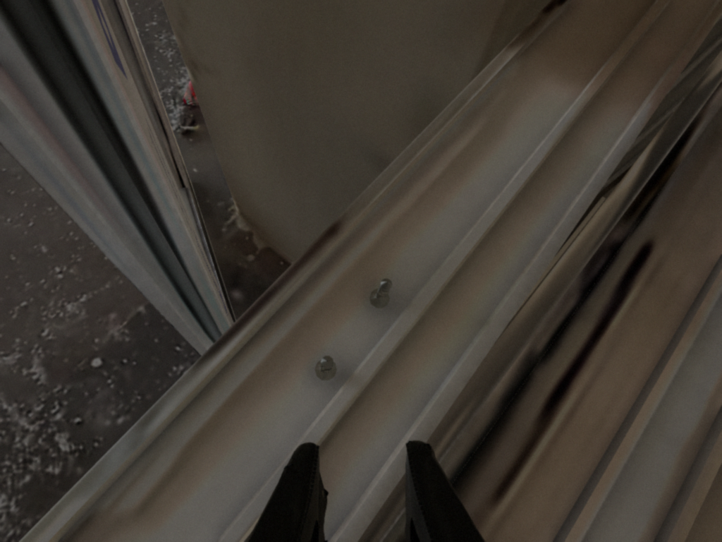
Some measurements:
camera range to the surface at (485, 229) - 171 millimeters.
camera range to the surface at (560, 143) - 195 millimeters.
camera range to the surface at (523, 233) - 176 millimeters.
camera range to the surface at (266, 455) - 137 millimeters.
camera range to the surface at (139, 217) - 191 millimeters.
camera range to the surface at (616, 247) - 172 millimeters.
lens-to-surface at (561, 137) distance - 195 millimeters.
